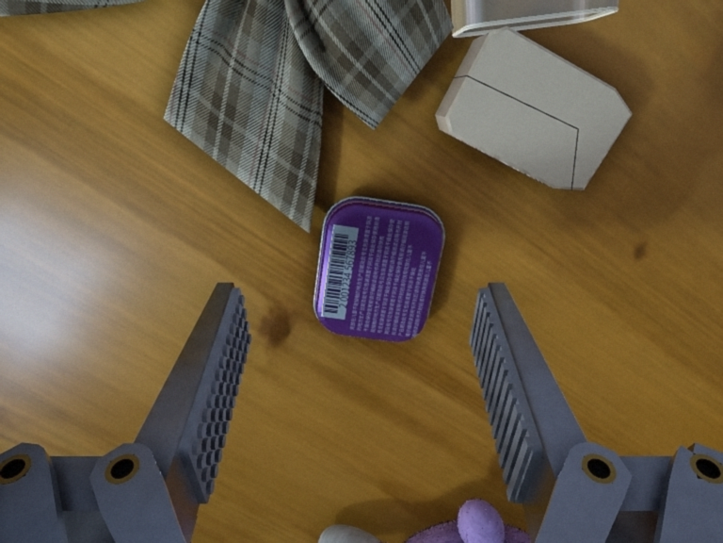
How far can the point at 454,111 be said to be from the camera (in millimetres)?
160

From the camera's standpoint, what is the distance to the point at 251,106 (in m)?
0.173

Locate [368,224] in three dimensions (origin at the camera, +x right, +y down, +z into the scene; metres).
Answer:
(0.003, -0.017, 0.182)

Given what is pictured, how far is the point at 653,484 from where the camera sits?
93 millimetres

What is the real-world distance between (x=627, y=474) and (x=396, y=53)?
0.126 metres

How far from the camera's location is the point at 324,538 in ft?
0.768

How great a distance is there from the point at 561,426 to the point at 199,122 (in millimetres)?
150

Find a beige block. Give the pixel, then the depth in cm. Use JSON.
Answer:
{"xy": [505, 81], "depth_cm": 15.7}

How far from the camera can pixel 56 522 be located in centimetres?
8.3

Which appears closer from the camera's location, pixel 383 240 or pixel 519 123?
pixel 519 123

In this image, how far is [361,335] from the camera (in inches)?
7.79

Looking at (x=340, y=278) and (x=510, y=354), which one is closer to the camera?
(x=510, y=354)

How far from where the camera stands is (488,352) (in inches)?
5.20

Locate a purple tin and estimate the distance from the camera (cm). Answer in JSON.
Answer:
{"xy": [370, 238], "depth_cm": 18.4}

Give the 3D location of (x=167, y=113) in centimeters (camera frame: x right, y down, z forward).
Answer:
(-6.9, -5.6, 17.5)

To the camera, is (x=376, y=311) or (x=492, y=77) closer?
(x=492, y=77)

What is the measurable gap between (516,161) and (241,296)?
0.330ft

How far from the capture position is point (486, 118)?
161 mm

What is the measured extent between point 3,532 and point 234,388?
2.34 inches

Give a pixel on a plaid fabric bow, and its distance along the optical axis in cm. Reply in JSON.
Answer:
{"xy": [260, 50], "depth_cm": 16.5}
